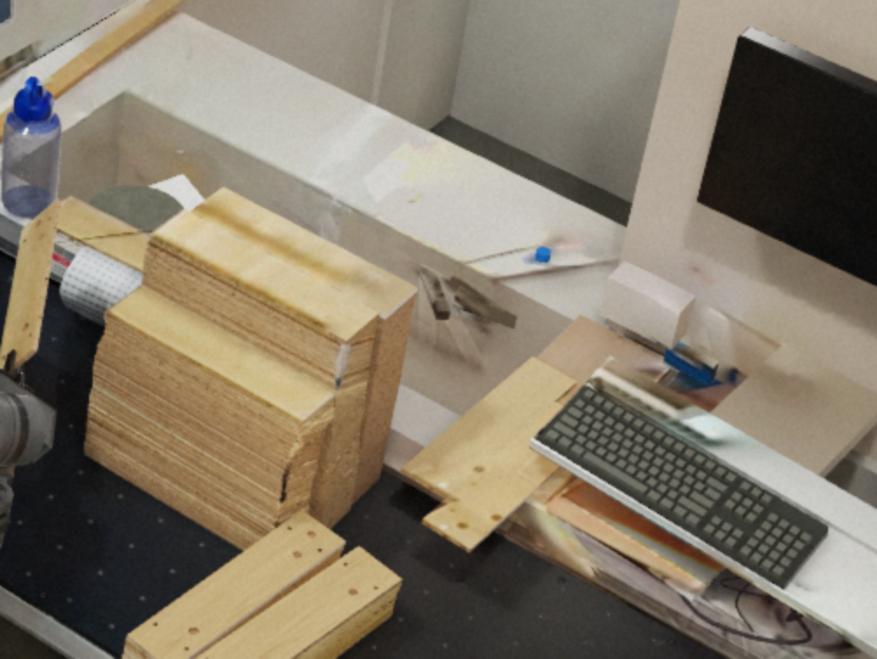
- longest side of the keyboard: 0.45 meters
